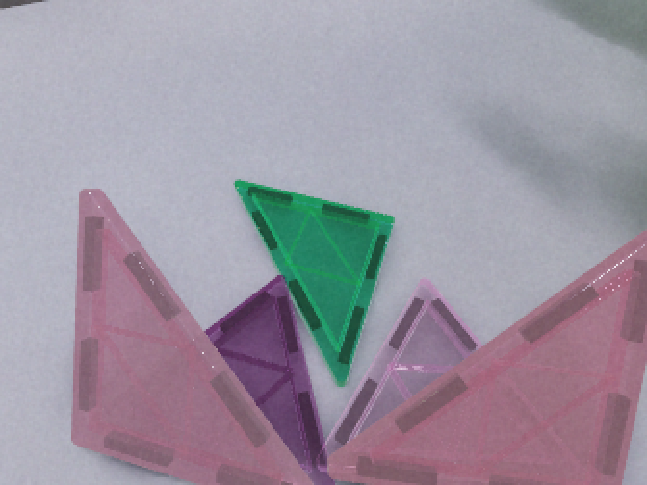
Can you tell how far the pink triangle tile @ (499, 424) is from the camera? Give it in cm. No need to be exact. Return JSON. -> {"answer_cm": 11}
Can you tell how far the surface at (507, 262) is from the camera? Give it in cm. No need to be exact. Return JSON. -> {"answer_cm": 16}
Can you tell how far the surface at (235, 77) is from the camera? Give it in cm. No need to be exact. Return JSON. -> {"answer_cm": 25}
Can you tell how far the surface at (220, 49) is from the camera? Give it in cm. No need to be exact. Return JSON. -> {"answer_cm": 27}
